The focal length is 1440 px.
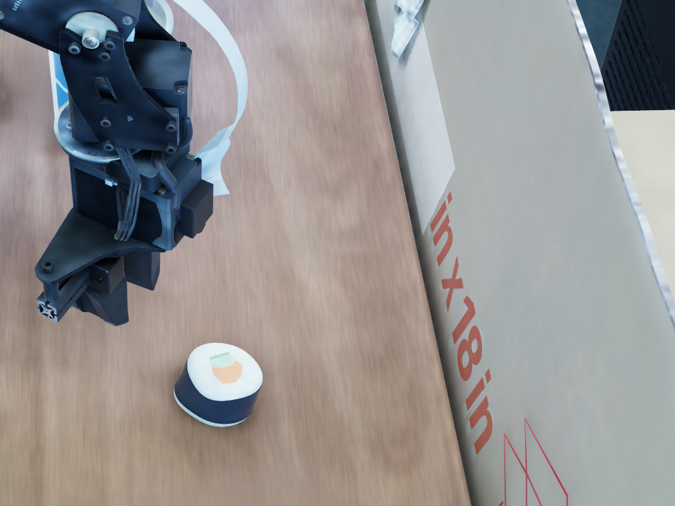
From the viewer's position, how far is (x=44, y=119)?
80.4 cm

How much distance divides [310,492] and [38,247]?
198mm

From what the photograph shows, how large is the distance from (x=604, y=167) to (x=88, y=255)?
219 mm

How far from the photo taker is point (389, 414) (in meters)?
0.696

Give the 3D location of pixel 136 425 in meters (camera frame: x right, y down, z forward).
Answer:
(-0.095, 0.081, 0.680)

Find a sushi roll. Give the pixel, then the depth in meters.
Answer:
(235, 382), 0.667 meters

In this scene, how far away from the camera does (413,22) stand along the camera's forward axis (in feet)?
2.769

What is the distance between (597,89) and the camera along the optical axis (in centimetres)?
62.6

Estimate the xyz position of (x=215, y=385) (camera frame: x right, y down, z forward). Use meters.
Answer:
(-0.056, 0.061, 0.665)

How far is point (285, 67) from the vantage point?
84.7 centimetres

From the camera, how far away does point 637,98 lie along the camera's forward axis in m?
1.453

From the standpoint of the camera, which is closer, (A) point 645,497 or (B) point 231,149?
(A) point 645,497

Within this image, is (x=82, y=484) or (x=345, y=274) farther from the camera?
(x=345, y=274)

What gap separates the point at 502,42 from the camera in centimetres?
72.8

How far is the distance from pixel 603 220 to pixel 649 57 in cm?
84.9

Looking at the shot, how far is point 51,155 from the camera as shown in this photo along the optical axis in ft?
2.583
